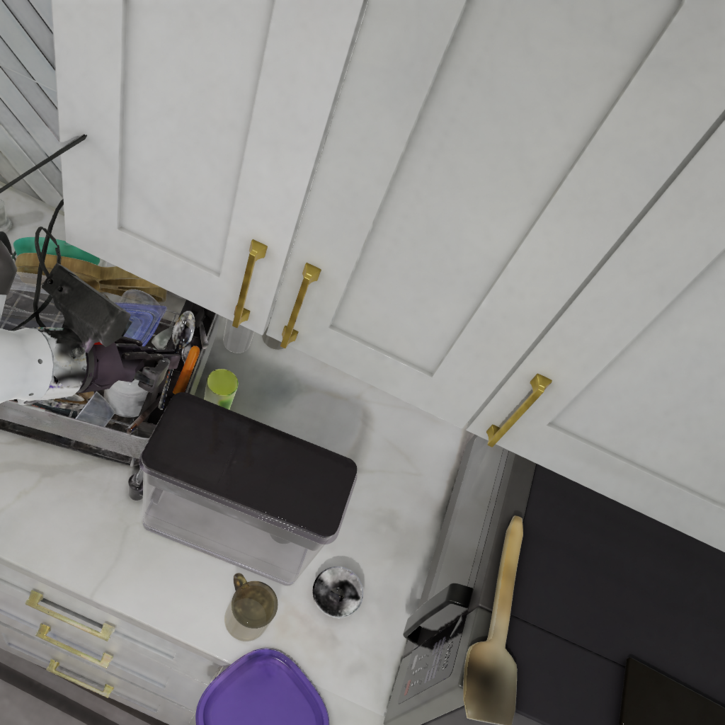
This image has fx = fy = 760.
How far is the wooden spatula at pixel (490,692) from where the picture was taken? -> About 35.1 in.
I need to know: is the amber mug at pixel (247,607) over 34 in from the camera? -> Yes.
At what distance from the camera does the spoon at pixel (185,331) appear? -> I'd estimate 42.7 in.
Which is closest to the camera between the clear container at pixel (218,533) and the surface at (136,161)? -> the surface at (136,161)
What's the spatial distance between the wooden spatula at pixel (490,692) and the amber mug at pixel (247,607)? -> approx 15.4 in
Quick one: depth of the surface at (190,608)? -> I'd say 46.4 in.
Is the separation between the surface at (279,624) and the camera under 20 in? -> No.
